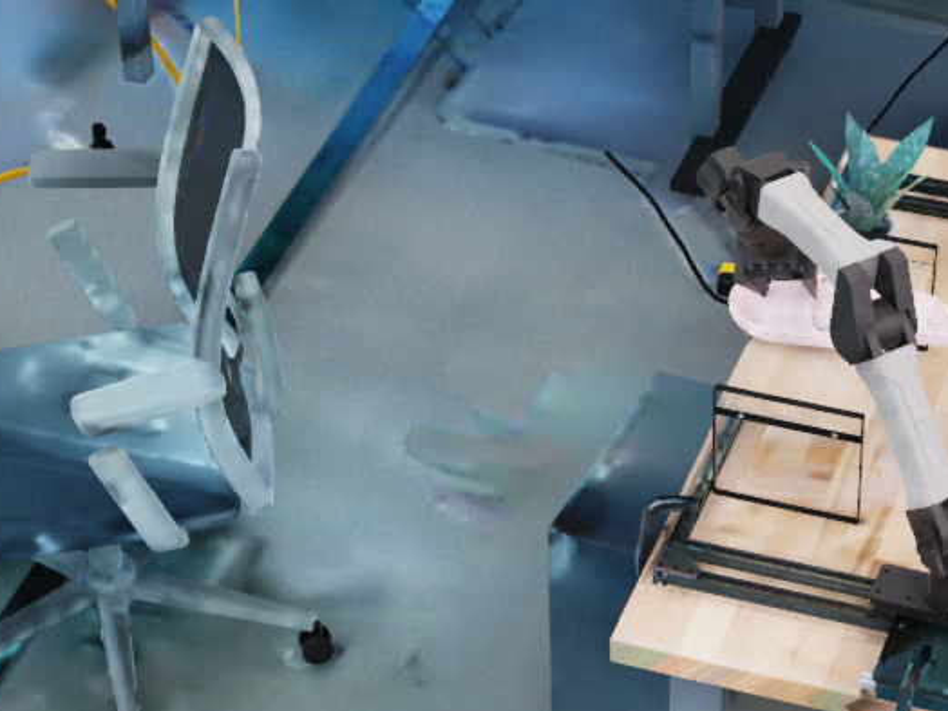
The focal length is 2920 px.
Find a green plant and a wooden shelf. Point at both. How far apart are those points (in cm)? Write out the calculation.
Green plant: at (876, 194), depth ~ 419.0 cm
Wooden shelf: at (802, 371), depth ~ 387.4 cm
Gap across the image ~ 29.3 cm
Depth gap = 419.0 - 387.4 = 31.6 cm
Distance = sqrt(gap across the image**2 + depth gap**2) = sqrt(29.3**2 + 31.6**2) = 43.1 cm
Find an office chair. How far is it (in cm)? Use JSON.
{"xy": [93, 480], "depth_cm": 453.1}
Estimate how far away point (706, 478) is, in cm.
391.2
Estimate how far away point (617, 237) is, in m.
5.87
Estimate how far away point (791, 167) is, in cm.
369.2
